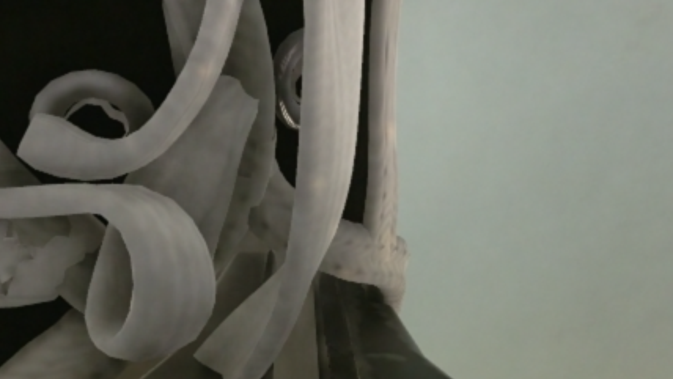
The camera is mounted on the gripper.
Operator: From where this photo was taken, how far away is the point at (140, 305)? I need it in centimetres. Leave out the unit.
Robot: 8.2
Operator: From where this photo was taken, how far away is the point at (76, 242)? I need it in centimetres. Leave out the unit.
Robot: 9.2
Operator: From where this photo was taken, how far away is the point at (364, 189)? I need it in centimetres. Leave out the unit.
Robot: 11.1
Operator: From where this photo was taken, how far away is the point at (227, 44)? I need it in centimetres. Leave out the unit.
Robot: 8.6
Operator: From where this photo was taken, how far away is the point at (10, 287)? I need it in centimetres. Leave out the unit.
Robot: 9.3
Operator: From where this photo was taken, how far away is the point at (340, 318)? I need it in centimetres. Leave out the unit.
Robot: 12.1
